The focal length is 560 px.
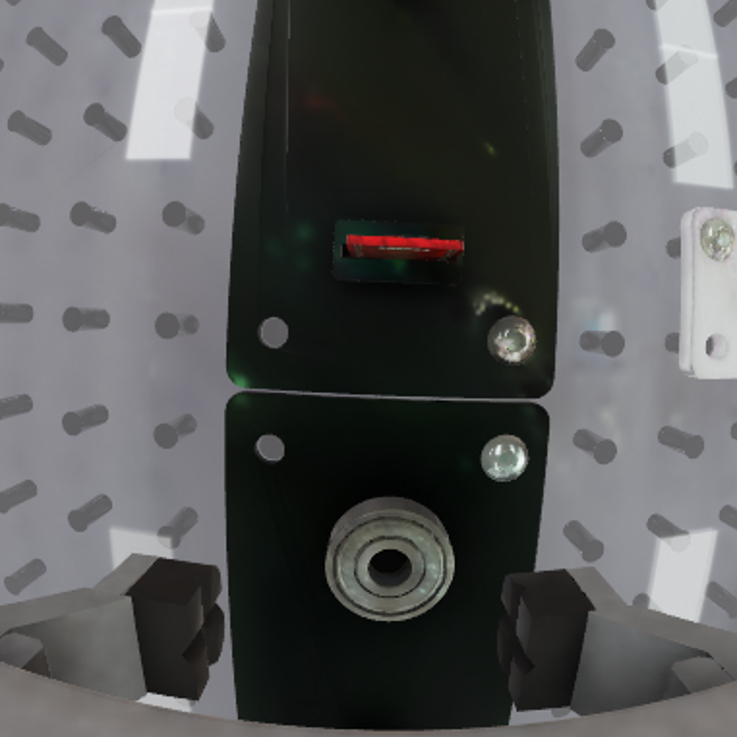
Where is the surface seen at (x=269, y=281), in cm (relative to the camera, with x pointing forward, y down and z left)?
(11.3, -1.8, 2.1)

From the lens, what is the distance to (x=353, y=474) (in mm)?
117

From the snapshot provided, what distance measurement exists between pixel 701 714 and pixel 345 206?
105 mm

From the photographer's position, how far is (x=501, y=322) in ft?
0.368

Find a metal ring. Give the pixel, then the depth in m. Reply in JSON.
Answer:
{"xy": [420, 530], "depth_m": 0.099}

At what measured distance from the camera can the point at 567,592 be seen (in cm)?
7.4

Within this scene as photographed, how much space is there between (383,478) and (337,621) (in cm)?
3.7

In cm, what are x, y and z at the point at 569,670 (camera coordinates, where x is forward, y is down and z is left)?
(6.9, 4.5, -2.8)

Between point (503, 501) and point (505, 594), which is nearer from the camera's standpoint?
point (505, 594)

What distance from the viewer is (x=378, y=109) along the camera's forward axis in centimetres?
10.9

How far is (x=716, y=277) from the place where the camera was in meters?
0.110

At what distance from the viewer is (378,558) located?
0.104m

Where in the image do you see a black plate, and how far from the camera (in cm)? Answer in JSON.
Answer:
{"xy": [370, 31], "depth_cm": 10.7}

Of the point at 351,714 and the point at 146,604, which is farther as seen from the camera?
the point at 351,714

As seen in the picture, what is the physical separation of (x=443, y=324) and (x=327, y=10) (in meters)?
0.076

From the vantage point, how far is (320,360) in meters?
0.115

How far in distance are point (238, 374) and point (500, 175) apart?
0.070 m

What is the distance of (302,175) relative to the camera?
0.111m
